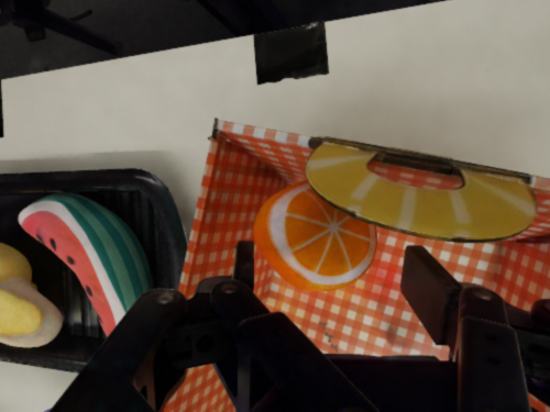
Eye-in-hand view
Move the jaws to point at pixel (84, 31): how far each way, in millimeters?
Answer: left: 232; up: 124
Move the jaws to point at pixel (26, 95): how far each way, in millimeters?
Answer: left: 231; up: 59
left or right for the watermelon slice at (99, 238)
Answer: left
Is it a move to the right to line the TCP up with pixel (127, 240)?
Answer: No
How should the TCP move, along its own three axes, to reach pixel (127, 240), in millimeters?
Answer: left: 124; down: 39; forward: 110
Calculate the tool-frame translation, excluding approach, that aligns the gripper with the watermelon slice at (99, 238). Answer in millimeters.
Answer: left: 137; down: 32
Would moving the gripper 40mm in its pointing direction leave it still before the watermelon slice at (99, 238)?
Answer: Yes
